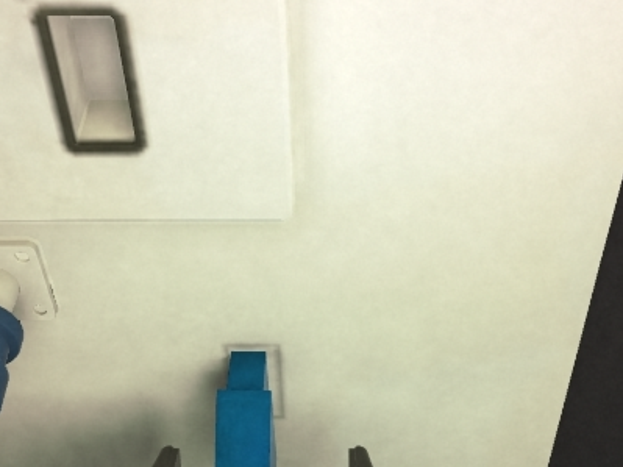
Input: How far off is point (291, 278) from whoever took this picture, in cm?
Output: Maybe 16.6 cm.
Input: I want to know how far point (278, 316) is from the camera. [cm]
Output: The depth is 17.2 cm.
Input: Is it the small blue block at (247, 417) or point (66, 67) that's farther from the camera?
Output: The small blue block at (247, 417) is further.
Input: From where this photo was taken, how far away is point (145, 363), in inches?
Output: Close to 7.1 in.
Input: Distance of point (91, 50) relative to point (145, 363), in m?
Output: Roughly 0.066 m in a straight line.
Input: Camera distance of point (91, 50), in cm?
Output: Depth: 13.8 cm.
